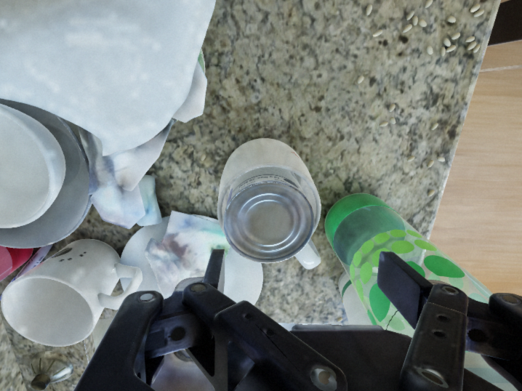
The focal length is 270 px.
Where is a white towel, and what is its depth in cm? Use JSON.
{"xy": [114, 29], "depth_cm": 14.2}
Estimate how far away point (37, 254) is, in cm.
34.5
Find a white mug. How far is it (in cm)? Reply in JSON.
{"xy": [59, 314], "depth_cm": 32.4}
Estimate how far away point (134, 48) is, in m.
0.151
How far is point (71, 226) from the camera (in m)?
0.284
